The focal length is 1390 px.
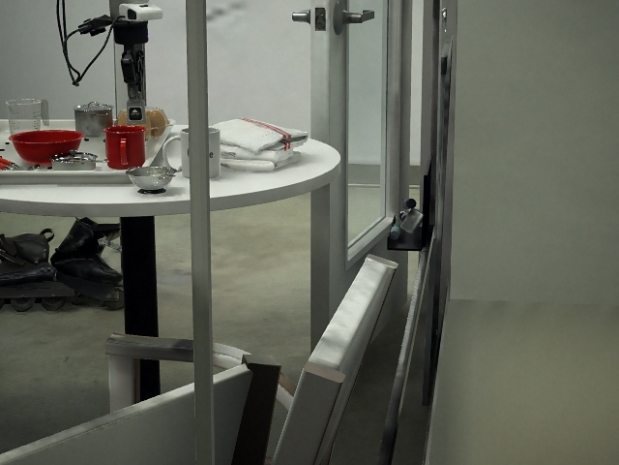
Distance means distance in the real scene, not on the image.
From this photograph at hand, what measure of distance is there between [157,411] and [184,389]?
0.05 meters

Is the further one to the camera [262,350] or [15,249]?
[15,249]

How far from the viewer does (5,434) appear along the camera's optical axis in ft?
11.25

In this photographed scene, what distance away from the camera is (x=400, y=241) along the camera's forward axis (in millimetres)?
3000

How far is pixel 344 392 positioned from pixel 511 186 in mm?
2501

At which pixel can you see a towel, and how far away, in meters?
(257, 139), 2.954 meters

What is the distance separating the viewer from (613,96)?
4333mm

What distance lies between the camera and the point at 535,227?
446.4cm

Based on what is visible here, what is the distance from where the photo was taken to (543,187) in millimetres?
4430

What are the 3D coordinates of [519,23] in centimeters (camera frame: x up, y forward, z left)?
(64.5, 431.8, -65.1)

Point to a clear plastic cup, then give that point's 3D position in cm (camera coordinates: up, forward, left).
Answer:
(22,121), at (26.0, 327.9, 67.4)

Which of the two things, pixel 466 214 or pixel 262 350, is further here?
pixel 466 214

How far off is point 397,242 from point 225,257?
213.8cm

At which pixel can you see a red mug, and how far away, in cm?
[131, 143], 292.2 cm

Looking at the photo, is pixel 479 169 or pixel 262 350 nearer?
pixel 262 350

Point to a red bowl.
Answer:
(43, 148)

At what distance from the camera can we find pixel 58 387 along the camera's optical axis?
3748 millimetres

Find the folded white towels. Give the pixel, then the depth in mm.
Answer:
[264,162], 2934 mm

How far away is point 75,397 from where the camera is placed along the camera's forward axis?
367.7cm

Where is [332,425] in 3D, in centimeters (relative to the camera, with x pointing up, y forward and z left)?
(-27.7, 200.4, -3.3)

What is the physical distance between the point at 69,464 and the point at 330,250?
2282 mm

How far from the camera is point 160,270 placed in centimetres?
489.2
